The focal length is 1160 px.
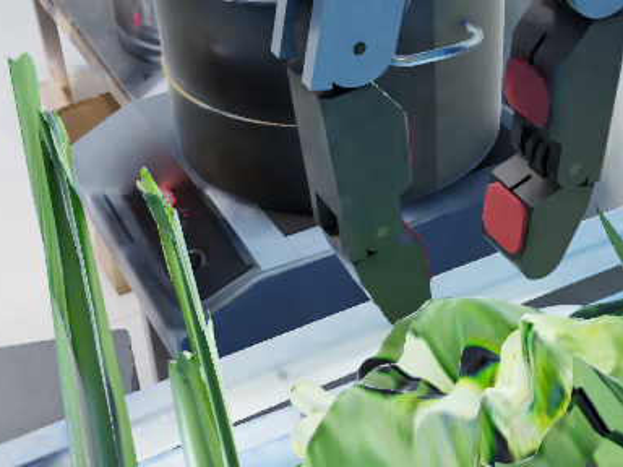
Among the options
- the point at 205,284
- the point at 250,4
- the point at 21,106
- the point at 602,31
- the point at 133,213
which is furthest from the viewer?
the point at 133,213

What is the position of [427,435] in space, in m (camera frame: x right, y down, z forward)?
(0.044, 0.077, 0.441)

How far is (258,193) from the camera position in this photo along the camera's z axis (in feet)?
4.191

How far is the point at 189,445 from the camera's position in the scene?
0.459 m

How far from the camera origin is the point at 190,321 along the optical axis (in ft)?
1.496

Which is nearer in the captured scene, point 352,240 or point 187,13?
point 352,240

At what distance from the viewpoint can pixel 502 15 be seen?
4.178ft

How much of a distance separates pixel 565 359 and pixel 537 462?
49mm

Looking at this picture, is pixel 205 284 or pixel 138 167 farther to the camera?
pixel 138 167

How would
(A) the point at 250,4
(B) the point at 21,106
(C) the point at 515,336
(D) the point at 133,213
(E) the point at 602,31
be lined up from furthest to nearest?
(D) the point at 133,213
(A) the point at 250,4
(B) the point at 21,106
(E) the point at 602,31
(C) the point at 515,336

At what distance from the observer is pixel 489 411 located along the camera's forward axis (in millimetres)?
430

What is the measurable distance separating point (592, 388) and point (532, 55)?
0.194 metres

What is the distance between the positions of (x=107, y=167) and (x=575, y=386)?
3.588ft

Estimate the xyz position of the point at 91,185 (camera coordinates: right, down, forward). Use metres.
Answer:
(-0.272, -0.059, 1.427)

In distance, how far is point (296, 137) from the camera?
121.1cm

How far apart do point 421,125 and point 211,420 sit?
2.651ft

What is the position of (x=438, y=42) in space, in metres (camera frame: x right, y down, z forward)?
(0.129, -0.193, 1.176)

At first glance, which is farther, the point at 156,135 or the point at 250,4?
the point at 156,135

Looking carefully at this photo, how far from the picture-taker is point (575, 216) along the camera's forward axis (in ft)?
1.908

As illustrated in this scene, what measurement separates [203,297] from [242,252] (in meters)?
0.065

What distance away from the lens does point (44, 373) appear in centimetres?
124.0

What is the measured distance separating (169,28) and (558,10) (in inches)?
30.06

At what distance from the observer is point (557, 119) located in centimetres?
53.9
